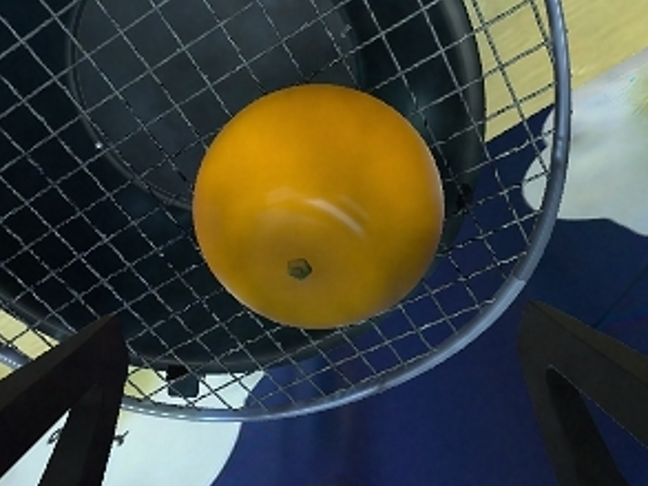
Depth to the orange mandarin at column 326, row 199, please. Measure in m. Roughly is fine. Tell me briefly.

About 0.12 meters from the camera.

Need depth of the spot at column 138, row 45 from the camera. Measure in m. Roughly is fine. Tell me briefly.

About 0.26 meters from the camera.

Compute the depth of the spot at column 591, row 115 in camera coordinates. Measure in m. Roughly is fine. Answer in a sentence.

It's 0.33 meters away.

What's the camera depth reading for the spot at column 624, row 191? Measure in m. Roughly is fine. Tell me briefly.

Close to 0.27 meters.

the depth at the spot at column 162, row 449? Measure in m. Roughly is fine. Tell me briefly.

Approximately 0.39 meters.

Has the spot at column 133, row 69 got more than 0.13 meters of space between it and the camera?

Yep.

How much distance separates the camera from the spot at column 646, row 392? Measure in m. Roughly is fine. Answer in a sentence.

That's 0.07 meters.

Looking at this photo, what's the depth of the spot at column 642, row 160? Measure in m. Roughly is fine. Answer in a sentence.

It's 0.28 meters away.

